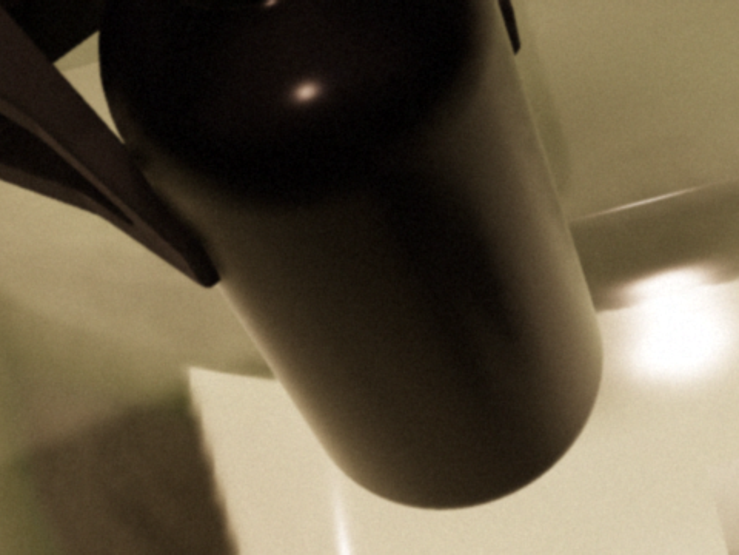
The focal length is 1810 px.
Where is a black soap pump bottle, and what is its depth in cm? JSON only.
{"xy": [328, 210], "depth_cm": 25.4}
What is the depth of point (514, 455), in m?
0.330
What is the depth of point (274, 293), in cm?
27.6
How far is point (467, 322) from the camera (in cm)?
29.0
